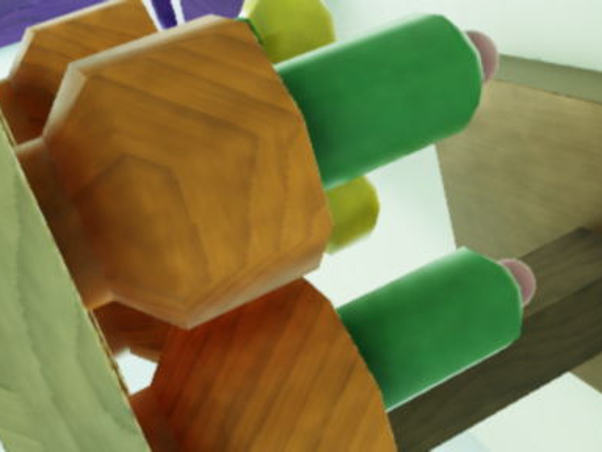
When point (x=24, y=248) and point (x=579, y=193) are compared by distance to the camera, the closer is point (x=24, y=248).
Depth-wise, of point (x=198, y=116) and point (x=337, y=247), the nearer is point (x=198, y=116).
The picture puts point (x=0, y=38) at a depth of 52.2 centimetres.
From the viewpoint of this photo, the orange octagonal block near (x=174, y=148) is 9.9 centimetres away.
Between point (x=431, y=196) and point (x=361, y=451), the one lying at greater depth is point (x=431, y=196).
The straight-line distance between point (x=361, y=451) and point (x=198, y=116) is 5.9 centimetres.
